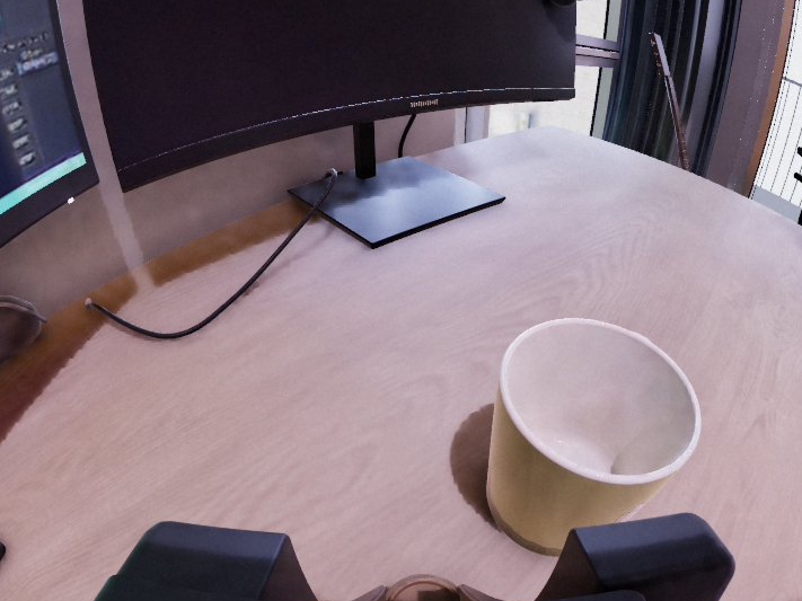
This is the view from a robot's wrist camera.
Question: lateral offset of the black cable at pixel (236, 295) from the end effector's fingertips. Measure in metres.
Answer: left by 0.140 metres

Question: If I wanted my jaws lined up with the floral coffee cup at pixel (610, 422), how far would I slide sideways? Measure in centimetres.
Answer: right by 9.5 centimetres

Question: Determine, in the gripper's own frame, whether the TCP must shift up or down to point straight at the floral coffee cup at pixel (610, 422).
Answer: up

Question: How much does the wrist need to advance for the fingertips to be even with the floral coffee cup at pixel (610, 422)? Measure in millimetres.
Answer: 73 millimetres

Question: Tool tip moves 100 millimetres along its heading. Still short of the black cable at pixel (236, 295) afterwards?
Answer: yep

